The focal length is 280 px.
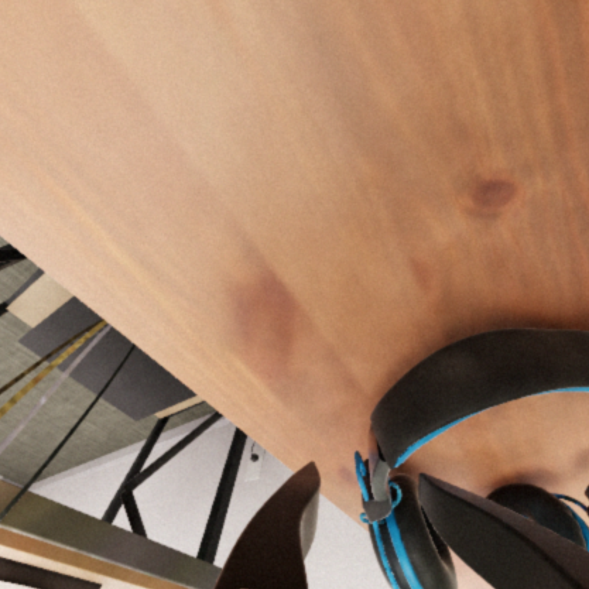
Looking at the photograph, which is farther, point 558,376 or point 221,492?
point 221,492

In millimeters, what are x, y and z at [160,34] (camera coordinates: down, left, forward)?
(-66, 34, 79)

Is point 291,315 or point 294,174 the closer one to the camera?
point 294,174

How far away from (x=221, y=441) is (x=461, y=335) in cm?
137.0

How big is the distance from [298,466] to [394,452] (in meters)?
0.108

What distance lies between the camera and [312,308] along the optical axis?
4.58 inches

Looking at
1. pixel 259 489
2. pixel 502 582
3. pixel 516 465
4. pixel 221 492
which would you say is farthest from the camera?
pixel 259 489

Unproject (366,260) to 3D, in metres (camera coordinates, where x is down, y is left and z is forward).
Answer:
(-0.012, -0.027, 0.103)

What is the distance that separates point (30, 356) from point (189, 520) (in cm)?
108.8

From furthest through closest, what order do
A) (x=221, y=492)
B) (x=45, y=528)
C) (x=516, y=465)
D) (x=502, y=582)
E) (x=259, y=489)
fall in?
(x=259, y=489) > (x=221, y=492) > (x=45, y=528) > (x=516, y=465) > (x=502, y=582)

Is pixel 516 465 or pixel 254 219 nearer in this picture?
pixel 254 219

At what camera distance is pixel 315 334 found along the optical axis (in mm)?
123

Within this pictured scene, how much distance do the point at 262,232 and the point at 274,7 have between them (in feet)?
0.181

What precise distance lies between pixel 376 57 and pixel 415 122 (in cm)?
1.9

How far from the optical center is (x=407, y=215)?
93mm

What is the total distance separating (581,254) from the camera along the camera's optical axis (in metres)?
0.092

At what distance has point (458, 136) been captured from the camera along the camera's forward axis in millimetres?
81

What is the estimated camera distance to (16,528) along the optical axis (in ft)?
0.912

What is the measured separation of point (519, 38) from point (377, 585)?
0.844 metres

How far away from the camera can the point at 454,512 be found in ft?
0.304

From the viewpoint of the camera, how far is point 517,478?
0.165 m

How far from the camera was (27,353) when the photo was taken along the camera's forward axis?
53.12 inches

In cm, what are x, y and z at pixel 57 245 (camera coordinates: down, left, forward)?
(-1.8, 9.3, 11.6)
